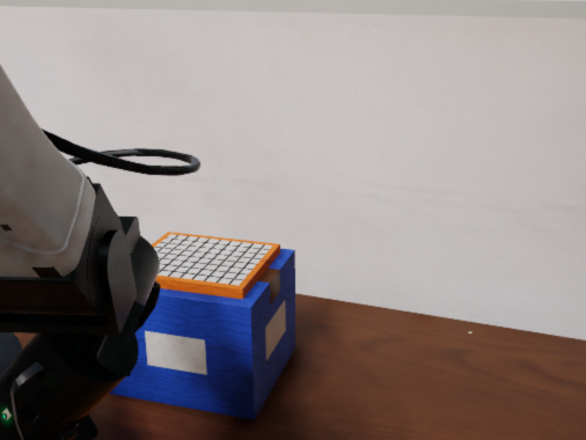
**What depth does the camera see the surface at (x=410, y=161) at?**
Maybe 74.9 cm.

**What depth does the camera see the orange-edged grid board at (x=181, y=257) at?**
Maybe 66.0 cm.

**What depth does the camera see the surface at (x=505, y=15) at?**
Maybe 66.2 cm.

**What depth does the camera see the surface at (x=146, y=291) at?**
Maybe 46.8 cm.

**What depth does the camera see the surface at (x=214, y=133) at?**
Maybe 82.6 cm.

